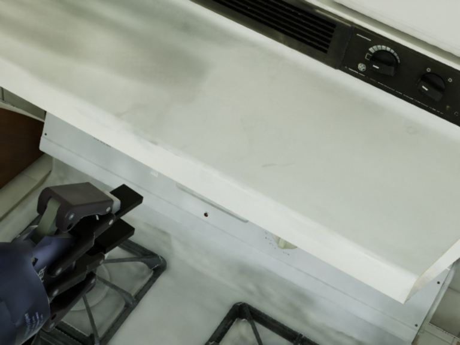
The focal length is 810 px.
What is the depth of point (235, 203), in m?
0.78
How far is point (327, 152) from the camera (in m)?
0.78
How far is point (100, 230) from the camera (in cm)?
61.0
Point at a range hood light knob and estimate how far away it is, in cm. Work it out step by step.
Location: (434, 87)
Edges: (419, 78), (443, 94)
Span in the image = √((443 − 419)² + (94 − 78)²) = 29 px
Physical span ≈ 2.6 cm
Depth = focal length × physical span / span in the image = 810 × 2.6 / 29 = 72.6 cm
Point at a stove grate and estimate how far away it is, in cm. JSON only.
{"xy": [160, 268], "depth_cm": 147.5}
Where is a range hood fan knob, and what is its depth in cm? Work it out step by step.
Location: (387, 64)
Edges: (373, 53), (394, 73)
Span in the image = √((394 − 373)² + (73 − 53)²) = 29 px
Physical span ≈ 2.8 cm
Depth = focal length × physical span / span in the image = 810 × 2.8 / 29 = 78.2 cm
